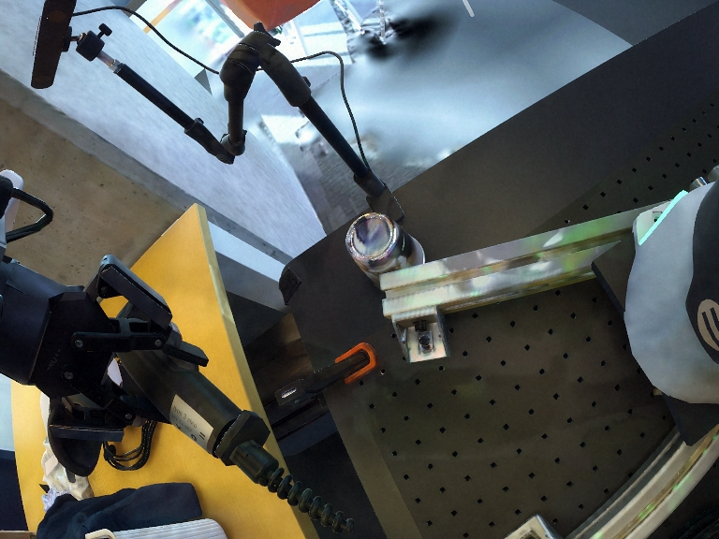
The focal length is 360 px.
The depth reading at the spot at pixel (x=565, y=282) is 27.6 cm.
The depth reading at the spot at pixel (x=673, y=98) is 28.7 cm.
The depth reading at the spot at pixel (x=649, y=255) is 19.3 cm.
